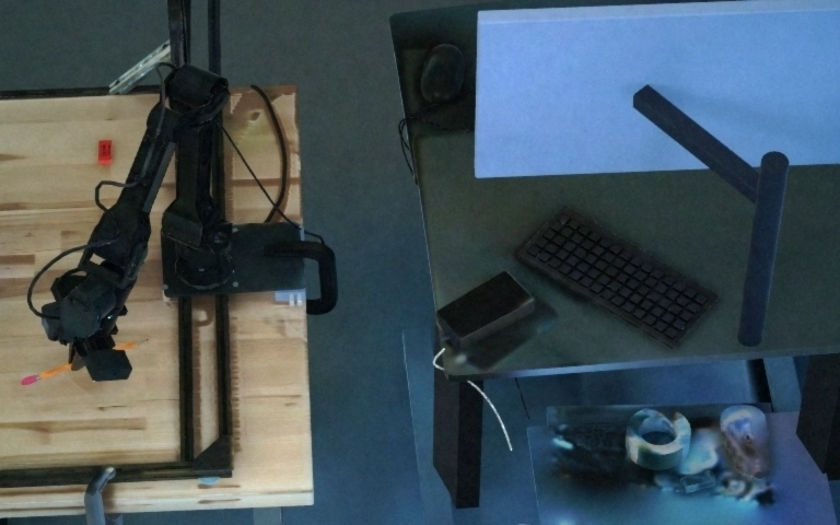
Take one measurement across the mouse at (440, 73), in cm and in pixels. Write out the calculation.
Real size ≈ 6.6 cm
Edges: (422, 71), (463, 77)
Size in pixels = √((463 - 422)² + (77 - 71)²) = 41 px
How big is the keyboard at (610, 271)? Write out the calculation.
Real size ≈ 27.5 cm
Edges: (540, 229), (695, 322)
Size in pixels = √((695 - 540)² + (322 - 229)²) = 181 px
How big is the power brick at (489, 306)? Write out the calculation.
Real size ≈ 13.8 cm
Edges: (443, 333), (524, 288)
Size in pixels = √((524 - 443)² + (333 - 288)²) = 93 px
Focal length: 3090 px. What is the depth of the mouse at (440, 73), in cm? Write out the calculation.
Distance = focal length · real size / size in pixels = 3090 · 6.6 / 41 = 497.4 cm
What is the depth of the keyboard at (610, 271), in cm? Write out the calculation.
Distance = focal length · real size / size in pixels = 3090 · 27.5 / 181 = 469.5 cm
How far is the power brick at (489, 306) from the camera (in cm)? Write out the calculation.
Distance = focal length · real size / size in pixels = 3090 · 13.8 / 93 = 458.5 cm
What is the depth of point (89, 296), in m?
4.341
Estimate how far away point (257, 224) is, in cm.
475.8
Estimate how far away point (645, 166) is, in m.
4.490
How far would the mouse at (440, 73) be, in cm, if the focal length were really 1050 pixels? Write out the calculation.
Distance = focal length · real size / size in pixels = 1050 · 6.6 / 41 = 169.0 cm
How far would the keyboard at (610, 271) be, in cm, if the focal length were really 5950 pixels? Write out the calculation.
Distance = focal length · real size / size in pixels = 5950 · 27.5 / 181 = 904.0 cm
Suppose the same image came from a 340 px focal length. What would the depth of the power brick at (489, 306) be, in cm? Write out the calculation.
Distance = focal length · real size / size in pixels = 340 · 13.8 / 93 = 50.5 cm
